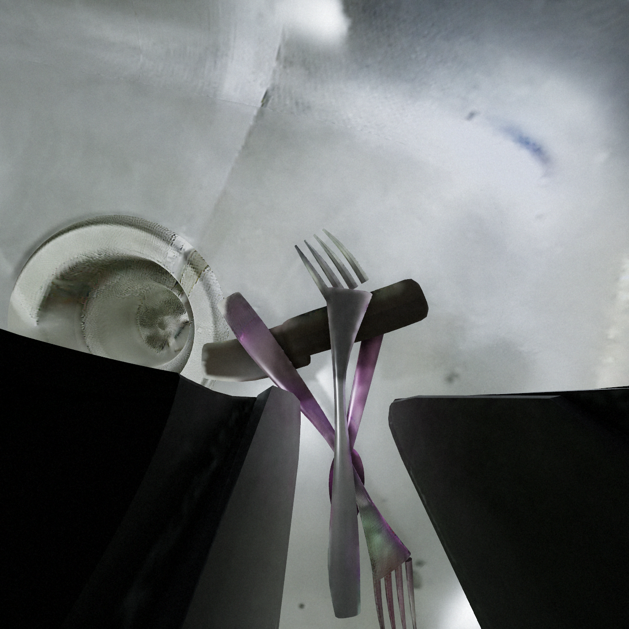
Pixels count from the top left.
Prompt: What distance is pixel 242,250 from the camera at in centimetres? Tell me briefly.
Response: Depth: 10.4 centimetres.

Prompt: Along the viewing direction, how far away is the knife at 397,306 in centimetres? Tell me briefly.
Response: Around 8.7 centimetres.

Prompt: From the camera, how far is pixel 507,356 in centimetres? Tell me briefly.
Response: 9.7 centimetres or so.

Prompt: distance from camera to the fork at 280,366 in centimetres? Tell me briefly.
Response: Looks like 9.0 centimetres.

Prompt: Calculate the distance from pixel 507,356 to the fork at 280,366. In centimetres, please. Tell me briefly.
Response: Close to 11.5 centimetres.

